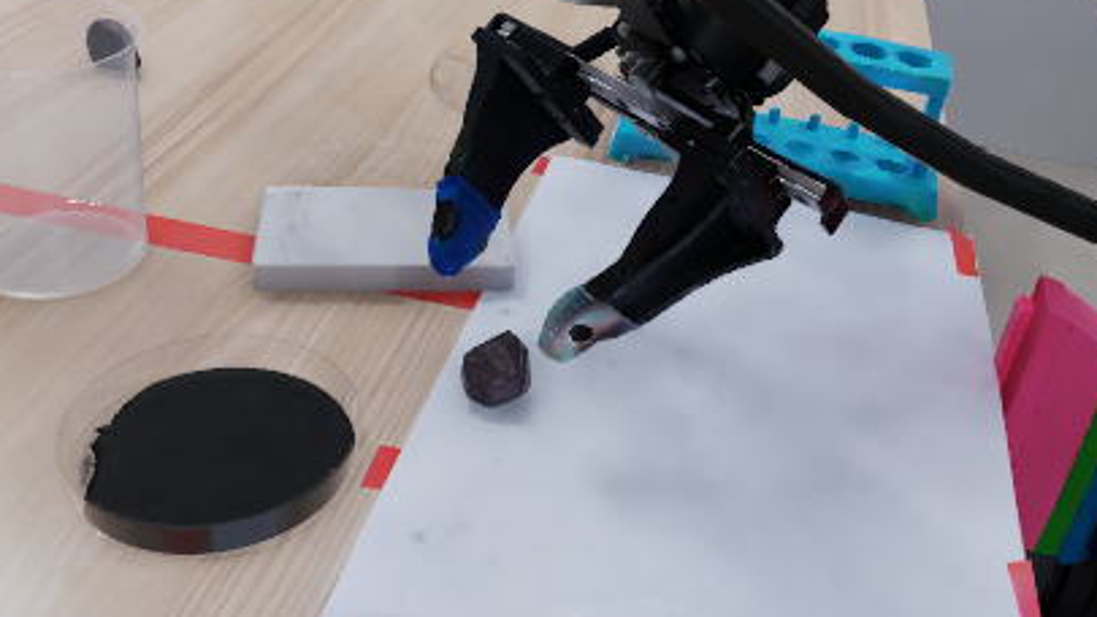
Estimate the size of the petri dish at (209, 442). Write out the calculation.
Physical span ≈ 9.2 cm
Edge pixels: (54, 446), (360, 446)
Apparent span = 360 - 54 = 306 px
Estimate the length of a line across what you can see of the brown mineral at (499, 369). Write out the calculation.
Physical span ≈ 2.5 cm
Edge pixels: (463, 388), (527, 356)
Apparent span = √((527 - 463)² + (388 - 356)²) = 72 px
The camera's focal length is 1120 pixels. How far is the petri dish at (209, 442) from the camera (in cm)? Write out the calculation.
Distance from the camera = focal length · physical span / apparent span = 1120 · 9.2 / 306 = 33.7 cm
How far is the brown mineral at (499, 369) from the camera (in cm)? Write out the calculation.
Distance from the camera = focal length · physical span / apparent span = 1120 · 2.5 / 72 = 38.9 cm
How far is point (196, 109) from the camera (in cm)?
55.3
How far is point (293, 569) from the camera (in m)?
0.33
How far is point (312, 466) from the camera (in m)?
0.36
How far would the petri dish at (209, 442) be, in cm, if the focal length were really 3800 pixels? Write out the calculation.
Distance from the camera = focal length · physical span / apparent span = 3800 · 9.2 / 306 = 114.2 cm
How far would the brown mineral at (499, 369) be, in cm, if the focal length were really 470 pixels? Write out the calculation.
Distance from the camera = focal length · physical span / apparent span = 470 · 2.5 / 72 = 16.3 cm
